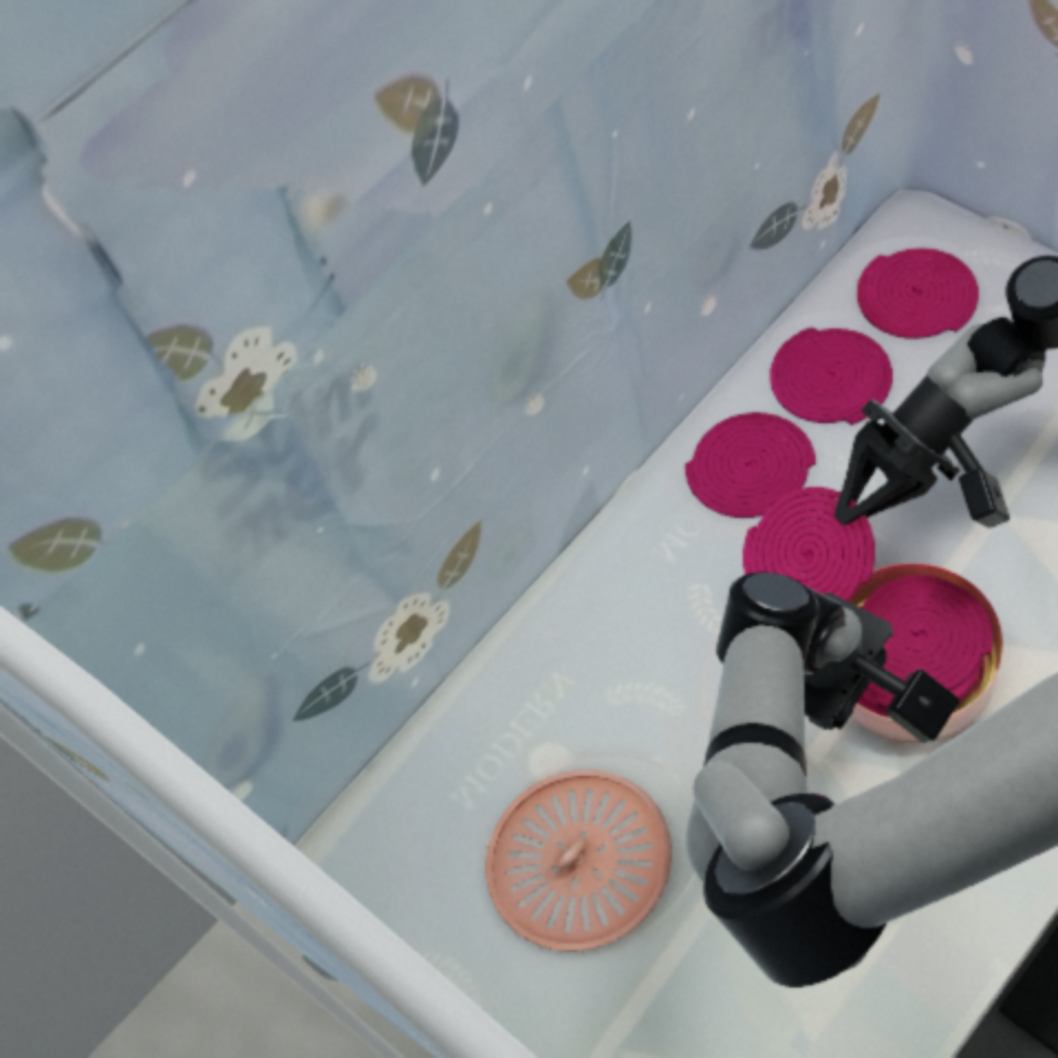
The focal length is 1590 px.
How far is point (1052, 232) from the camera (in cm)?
168.0
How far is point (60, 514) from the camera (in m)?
1.01
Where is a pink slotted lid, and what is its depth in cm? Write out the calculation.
Location: (510, 823)
Edges: (511, 927), (645, 793)
Apparent size = sqrt((645 - 511)^2 + (927 - 793)^2) = 190 px
Real size: about 16.3 cm
Depth = focal length * real size / apparent size = 1590 * 16.3 / 190 = 136.4 cm
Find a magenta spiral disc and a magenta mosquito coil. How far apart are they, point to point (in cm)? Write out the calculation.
Magenta spiral disc: at (810, 369), depth: about 164.1 cm
Magenta mosquito coil: at (935, 276), depth: about 168.6 cm
Difference in the image plane: about 17.0 cm
Depth difference = 168.6 - 164.1 = 4.5 cm
Distance = sqrt(difference in the image plane^2 + depth difference^2) = sqrt(17.0^2 + 4.5^2) = 17.6 cm
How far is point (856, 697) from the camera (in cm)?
127.5
